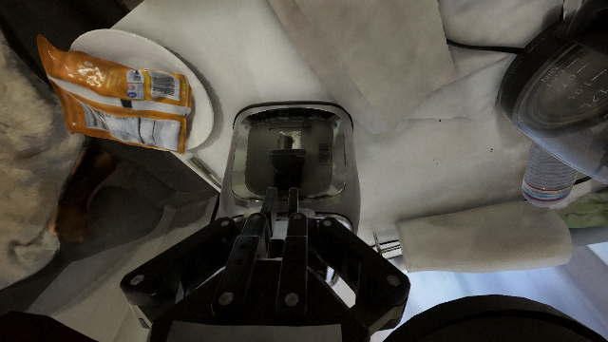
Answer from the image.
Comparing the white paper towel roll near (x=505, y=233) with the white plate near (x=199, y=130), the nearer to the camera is the white plate.
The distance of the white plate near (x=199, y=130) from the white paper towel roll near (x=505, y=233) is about 59.7 centimetres.
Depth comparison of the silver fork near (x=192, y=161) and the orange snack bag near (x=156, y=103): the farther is the silver fork.
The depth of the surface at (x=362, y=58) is 23.7 centimetres.
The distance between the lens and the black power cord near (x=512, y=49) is 26.2 centimetres.
